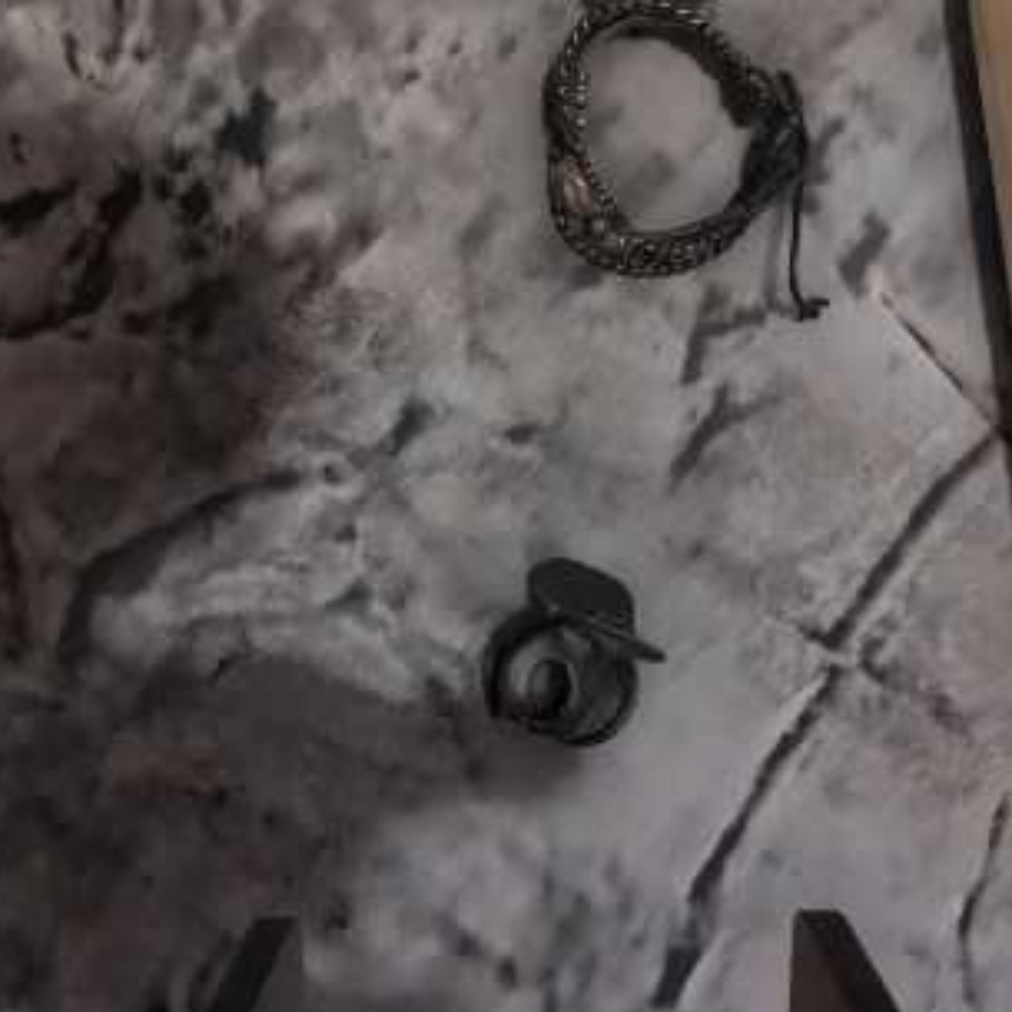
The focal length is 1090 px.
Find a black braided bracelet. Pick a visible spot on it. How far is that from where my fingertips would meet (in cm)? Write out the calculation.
Where the fingertips would meet: pixel (547, 946), depth ≈ 16.3 cm
Black braided bracelet: pixel (791, 131), depth ≈ 29.0 cm
Ahead = object depth - fingertip depth = 29.0 - 16.3 = 12.7 cm
Right of the fingertips ≈ 6.6 cm
Down from the fingertips ≈ -17.5 cm
Distance = sqrt(ahead^2 + right^2 + down^2) = sqrt(12.7^2 + 6.6^2 + (-17.5)^2) = 22.6 cm
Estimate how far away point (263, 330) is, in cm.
30.6
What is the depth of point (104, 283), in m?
0.303
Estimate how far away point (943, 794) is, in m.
0.384
